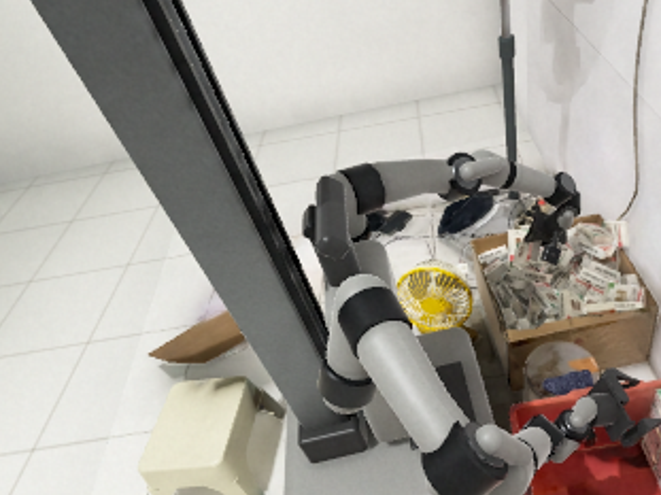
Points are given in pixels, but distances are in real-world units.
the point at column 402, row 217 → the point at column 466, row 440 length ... 149 cm.
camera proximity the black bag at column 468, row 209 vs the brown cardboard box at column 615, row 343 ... The brown cardboard box.
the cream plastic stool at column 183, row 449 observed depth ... 127 cm.
